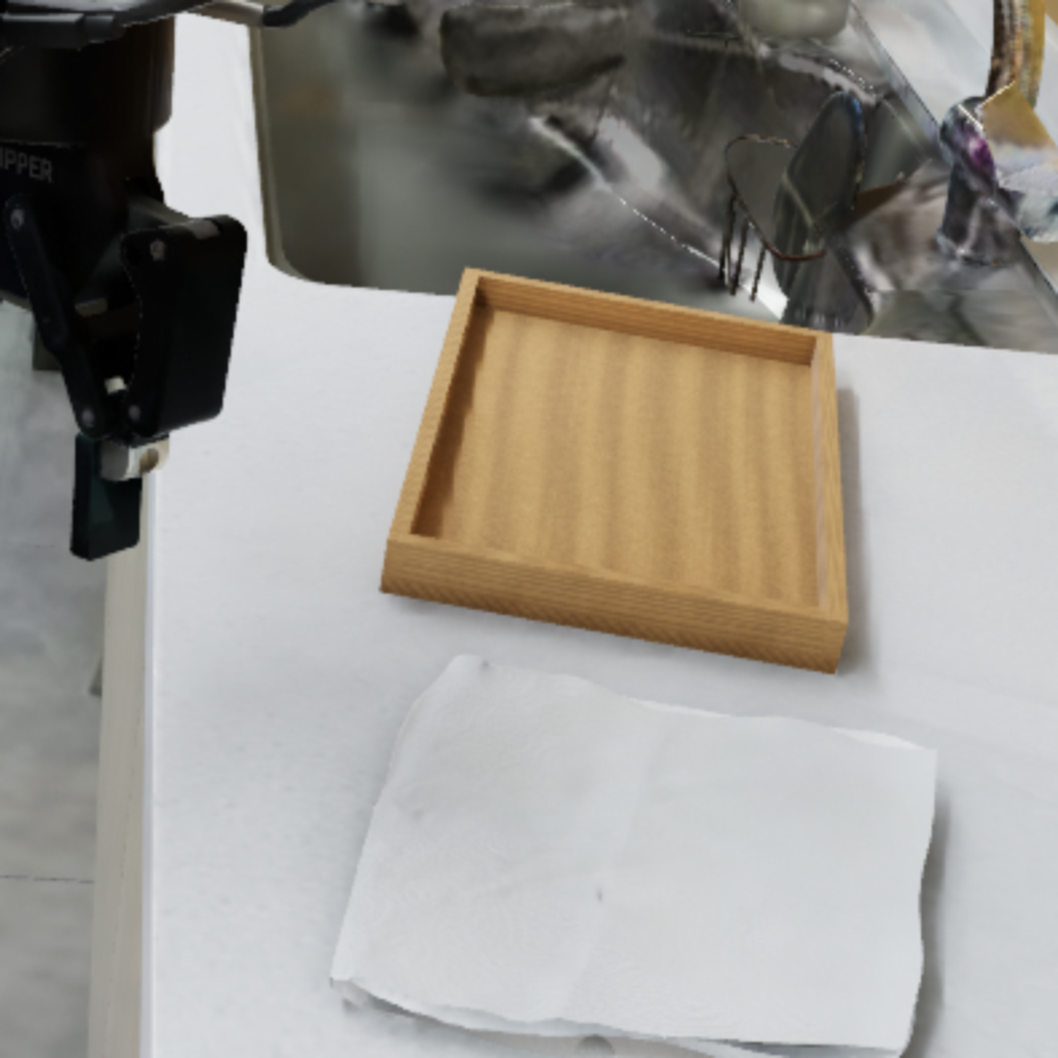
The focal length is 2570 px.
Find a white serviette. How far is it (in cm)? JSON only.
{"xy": [621, 949], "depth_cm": 85.0}
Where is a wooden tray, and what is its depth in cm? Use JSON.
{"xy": [825, 393], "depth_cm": 124.1}
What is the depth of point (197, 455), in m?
1.141
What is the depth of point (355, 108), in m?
2.149
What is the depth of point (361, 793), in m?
0.929
